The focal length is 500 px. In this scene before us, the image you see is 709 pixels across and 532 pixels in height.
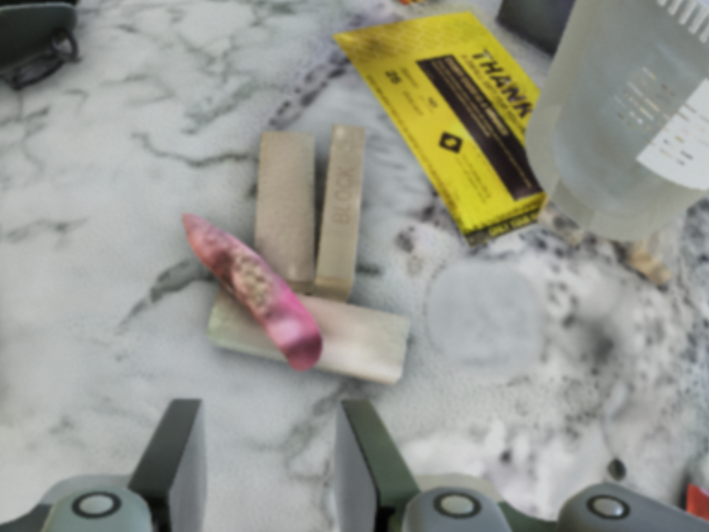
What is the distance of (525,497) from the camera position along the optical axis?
0.18 m

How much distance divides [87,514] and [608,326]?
0.23m

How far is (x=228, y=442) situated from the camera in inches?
7.09

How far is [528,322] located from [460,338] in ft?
0.12

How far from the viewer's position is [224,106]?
250 mm

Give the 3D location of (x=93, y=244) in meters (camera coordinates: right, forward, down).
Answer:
(-0.119, 0.208, -0.012)

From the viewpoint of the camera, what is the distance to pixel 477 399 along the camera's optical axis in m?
0.20

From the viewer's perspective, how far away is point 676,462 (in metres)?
0.20

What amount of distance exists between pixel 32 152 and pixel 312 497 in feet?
0.74

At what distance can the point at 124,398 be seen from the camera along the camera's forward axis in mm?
181

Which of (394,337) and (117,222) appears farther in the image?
(117,222)

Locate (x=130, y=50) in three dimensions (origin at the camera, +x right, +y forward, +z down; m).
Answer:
(-0.130, 0.265, -0.134)

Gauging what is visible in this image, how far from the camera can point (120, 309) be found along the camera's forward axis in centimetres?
19.7

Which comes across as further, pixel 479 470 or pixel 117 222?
pixel 117 222

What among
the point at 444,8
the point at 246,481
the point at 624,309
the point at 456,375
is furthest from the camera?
the point at 444,8

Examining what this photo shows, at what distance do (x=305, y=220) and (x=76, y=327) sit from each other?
0.358 feet

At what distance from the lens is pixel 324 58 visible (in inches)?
10.74
